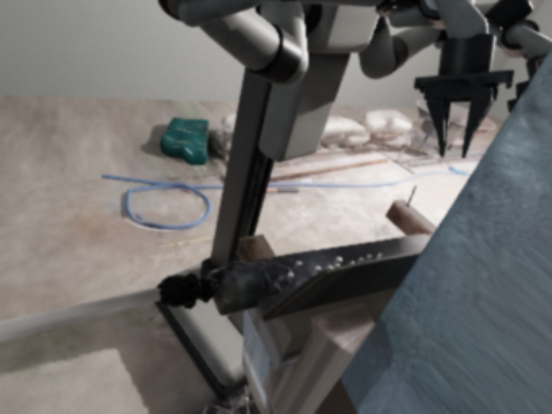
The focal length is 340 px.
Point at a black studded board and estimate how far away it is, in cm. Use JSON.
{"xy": [336, 272], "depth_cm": 32.7}
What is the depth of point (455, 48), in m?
0.417
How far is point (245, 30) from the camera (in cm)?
51.3
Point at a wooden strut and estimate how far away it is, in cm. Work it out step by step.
Location: (407, 221)
Edge pixels: (401, 231), (418, 211)
Size in the image = √((418 - 401)² + (231 - 211)²) = 26 px
True size ≈ 5.3 cm
Depth = focal length × true size / size in the image = 340 × 5.3 / 26 = 69.3 cm
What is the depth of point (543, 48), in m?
0.634
